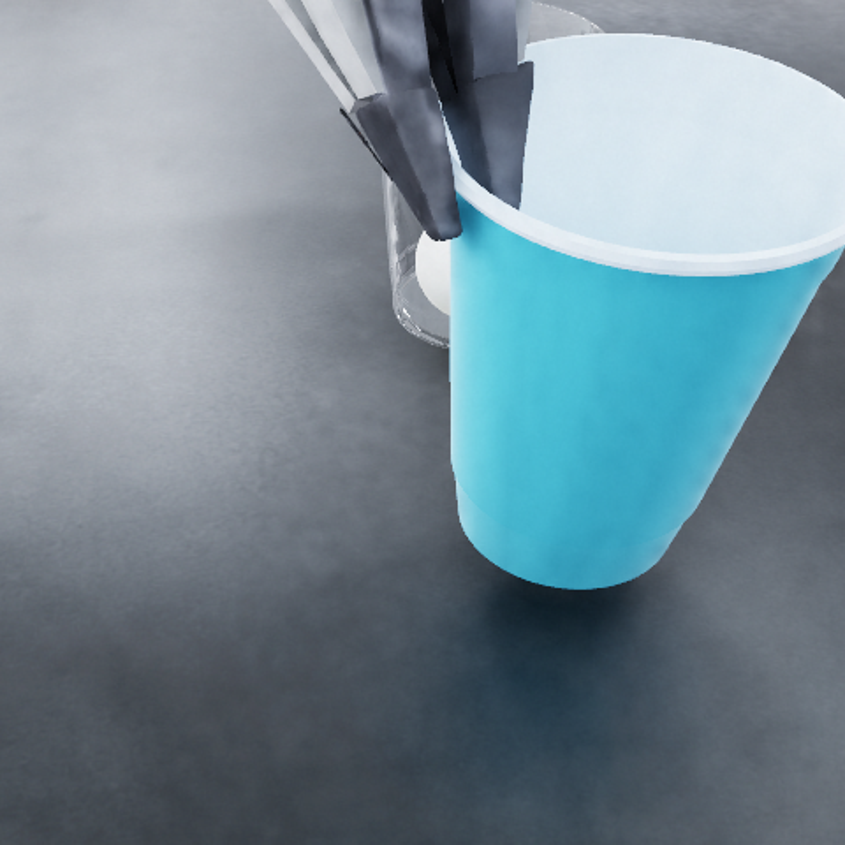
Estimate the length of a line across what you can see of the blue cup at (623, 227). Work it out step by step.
Physical size ≈ 12.0 cm
Edges: (457, 494), (734, 49)
Size in the image = √((734 - 457)² + (494 - 49)²) = 524 px
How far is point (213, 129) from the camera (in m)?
0.52
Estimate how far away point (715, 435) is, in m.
0.26
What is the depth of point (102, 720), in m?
0.29
